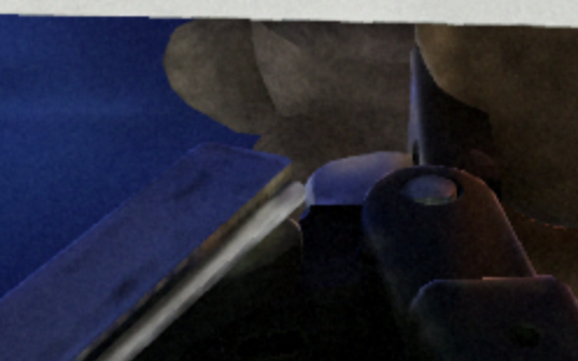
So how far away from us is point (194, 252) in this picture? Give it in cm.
10.9 cm, roughly.
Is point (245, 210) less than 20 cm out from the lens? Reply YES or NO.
YES
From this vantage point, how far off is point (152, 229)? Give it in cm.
11.2 cm.
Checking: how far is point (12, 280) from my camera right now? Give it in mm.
Estimated at 232 mm.
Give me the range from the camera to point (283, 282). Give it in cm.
That's 12.1 cm.
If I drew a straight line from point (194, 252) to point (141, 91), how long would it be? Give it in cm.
Around 15.1 cm, point to point.
